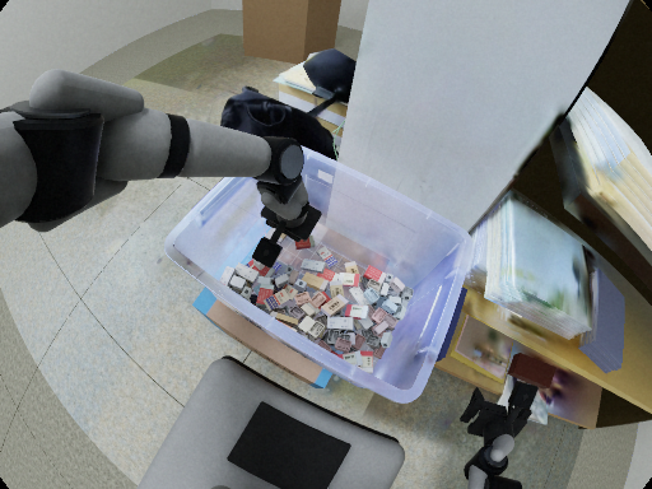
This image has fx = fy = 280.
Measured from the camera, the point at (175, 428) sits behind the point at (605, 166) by 26 cm.
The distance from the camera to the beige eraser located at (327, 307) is 51 cm.
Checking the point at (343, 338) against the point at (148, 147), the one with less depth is the point at (148, 147).
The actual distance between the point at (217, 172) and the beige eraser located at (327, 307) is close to 33 cm.
